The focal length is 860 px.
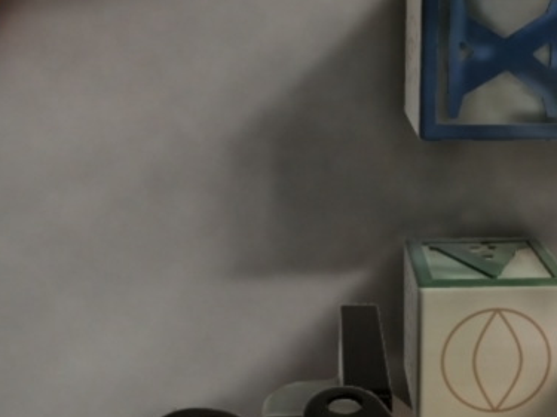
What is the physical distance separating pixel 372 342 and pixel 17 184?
0.089 meters

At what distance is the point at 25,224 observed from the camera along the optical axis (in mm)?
193

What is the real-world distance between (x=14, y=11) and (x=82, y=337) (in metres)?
0.073

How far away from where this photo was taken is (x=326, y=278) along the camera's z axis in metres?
0.193

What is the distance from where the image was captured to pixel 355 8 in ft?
0.580

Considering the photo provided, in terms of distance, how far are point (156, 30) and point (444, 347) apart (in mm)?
87

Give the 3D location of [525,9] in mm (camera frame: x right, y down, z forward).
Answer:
(43, -35, 146)

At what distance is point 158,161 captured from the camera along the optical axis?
0.617 feet

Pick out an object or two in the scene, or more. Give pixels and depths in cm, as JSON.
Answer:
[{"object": "letter block", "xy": [538, 30], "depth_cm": 14.6}]

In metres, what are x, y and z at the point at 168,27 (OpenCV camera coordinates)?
(-0.023, -0.038, 0.180)

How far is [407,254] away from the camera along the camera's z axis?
0.180 metres

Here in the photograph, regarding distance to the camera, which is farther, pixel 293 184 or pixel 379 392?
pixel 293 184

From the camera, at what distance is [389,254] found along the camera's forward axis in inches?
7.50

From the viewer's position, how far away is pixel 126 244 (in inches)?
7.61

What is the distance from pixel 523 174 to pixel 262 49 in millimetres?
63

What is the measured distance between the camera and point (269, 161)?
18.6cm
